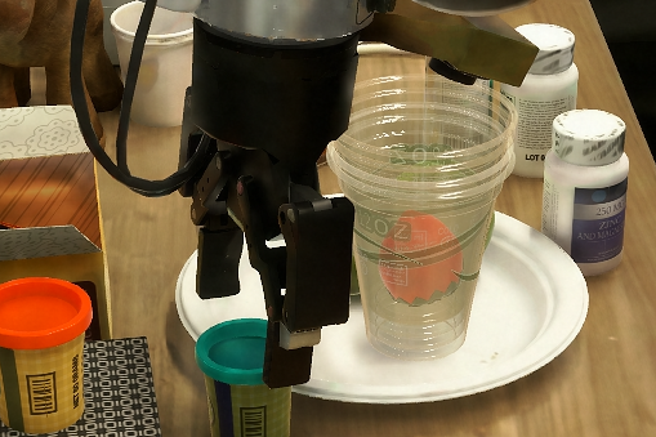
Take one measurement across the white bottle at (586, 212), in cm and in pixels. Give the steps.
Actual size ≈ 4.5 cm
Endpoints: (542, 210), (624, 215)
Apparent size = √((624 - 542)² + (215 - 210)²) = 82 px
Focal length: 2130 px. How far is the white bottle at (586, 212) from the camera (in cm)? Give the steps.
Depth = focal length × actual size / apparent size = 2130 × 4.5 / 82 = 116.9 cm
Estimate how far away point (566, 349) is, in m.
1.121
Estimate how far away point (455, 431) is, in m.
1.056
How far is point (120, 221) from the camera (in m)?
1.244
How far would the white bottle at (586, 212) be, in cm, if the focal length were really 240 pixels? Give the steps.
Depth = focal length × actual size / apparent size = 240 × 4.5 / 82 = 13.2 cm
